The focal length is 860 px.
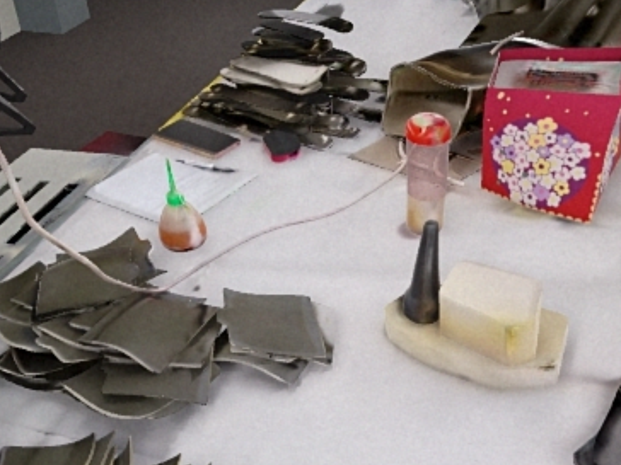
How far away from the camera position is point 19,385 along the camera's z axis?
1103 millimetres

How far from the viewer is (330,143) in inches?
62.54

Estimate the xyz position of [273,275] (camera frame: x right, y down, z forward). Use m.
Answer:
(-0.053, 0.063, 1.270)

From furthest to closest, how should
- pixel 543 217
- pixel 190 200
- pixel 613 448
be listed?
pixel 190 200
pixel 543 217
pixel 613 448

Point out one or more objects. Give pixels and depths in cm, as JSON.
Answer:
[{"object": "red floral container", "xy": [577, 97], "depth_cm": 125.2}]

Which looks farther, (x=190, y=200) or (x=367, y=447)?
(x=190, y=200)

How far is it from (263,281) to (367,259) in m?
0.16

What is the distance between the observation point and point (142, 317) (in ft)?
3.63

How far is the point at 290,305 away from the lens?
1.16m

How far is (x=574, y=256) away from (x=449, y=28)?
99.0cm

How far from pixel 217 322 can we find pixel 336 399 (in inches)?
7.47

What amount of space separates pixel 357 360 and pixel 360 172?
49.3 cm

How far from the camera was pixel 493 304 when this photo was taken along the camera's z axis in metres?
1.00

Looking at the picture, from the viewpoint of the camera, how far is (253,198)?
146.2cm

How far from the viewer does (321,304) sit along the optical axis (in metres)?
1.20

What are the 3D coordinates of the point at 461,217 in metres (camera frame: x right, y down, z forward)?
(0.243, -0.024, 1.368)

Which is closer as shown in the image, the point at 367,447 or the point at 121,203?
the point at 367,447

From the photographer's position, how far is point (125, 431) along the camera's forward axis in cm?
102.4
